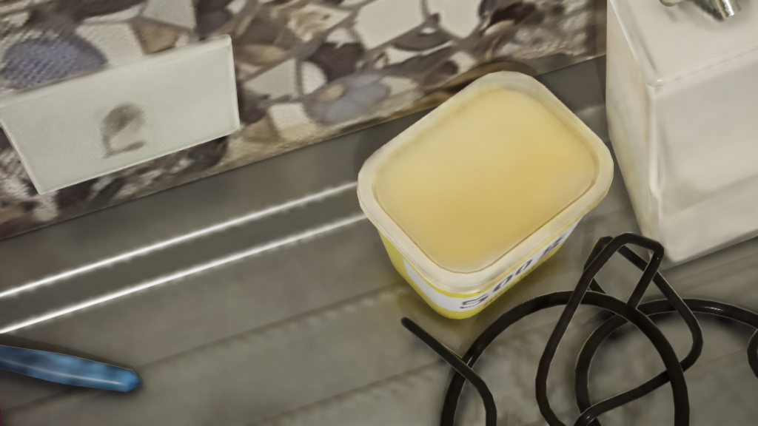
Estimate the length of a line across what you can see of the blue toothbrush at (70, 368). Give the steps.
Actual size ≈ 1.5 cm
Edge pixels: (68, 384), (73, 355)
Apparent size = √((73 - 68)² + (384 - 355)²) = 29 px
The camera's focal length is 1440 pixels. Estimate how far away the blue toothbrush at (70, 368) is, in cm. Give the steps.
Depth = focal length × actual size / apparent size = 1440 × 1.5 / 29 = 74.5 cm
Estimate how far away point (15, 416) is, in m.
0.752
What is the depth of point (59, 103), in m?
0.683
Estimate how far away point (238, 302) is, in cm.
78.3
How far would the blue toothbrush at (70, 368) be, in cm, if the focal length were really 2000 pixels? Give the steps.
Depth = focal length × actual size / apparent size = 2000 × 1.5 / 29 = 103.4 cm
